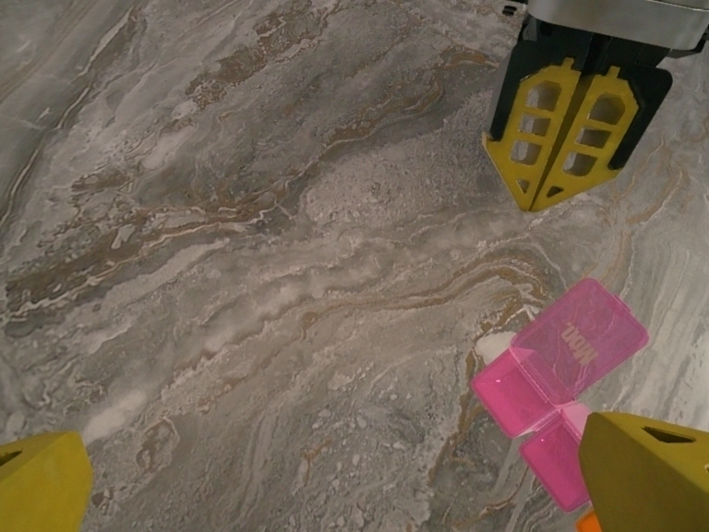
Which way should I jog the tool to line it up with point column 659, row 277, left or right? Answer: right
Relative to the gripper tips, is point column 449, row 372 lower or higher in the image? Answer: higher
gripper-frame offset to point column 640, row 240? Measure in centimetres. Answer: 15.8 cm to the right, then 3.7 cm down, then 16.5 cm forward
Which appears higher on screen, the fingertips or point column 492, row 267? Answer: point column 492, row 267
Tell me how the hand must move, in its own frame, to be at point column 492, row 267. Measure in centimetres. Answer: 7.9 cm to the right, then 4.7 cm down, then 15.7 cm forward
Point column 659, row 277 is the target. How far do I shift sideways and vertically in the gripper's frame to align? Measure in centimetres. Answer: 16.1 cm to the right, then 5.0 cm down
